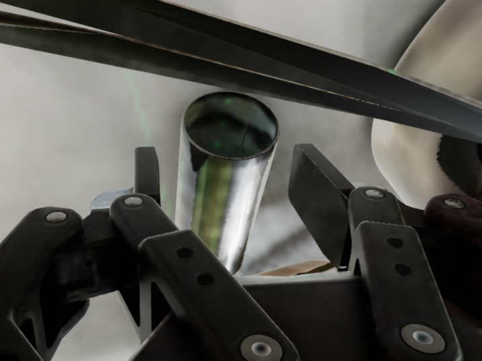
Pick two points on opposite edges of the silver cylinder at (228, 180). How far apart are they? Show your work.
Physical span ~ 3.1 cm
Edges: (178, 166), (263, 191)
Apparent span = sqrt((263 - 178)**2 + (191 - 166)**2) = 89 px
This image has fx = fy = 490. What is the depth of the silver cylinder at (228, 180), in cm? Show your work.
Distance from the camera = focal length * physical span / apparent span = 490 * 3.1 / 89 = 17.1 cm
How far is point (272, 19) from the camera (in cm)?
15.4
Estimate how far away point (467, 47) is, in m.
0.16
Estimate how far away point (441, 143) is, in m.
0.17
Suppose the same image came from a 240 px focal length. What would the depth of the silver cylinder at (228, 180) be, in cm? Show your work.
Distance from the camera = focal length * physical span / apparent span = 240 * 3.1 / 89 = 8.4 cm
